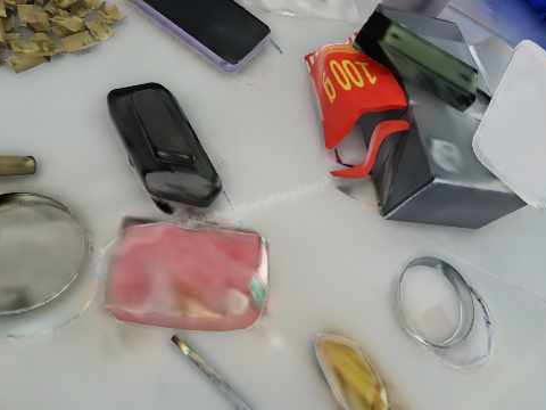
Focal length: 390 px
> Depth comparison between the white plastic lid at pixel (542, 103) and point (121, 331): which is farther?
white plastic lid at pixel (542, 103)
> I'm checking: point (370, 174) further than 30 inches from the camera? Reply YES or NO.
NO
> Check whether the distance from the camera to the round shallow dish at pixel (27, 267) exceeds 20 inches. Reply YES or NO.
NO
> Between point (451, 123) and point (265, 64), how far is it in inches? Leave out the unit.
7.5
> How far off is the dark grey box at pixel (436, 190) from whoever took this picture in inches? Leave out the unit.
11.9
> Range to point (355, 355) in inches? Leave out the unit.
11.5
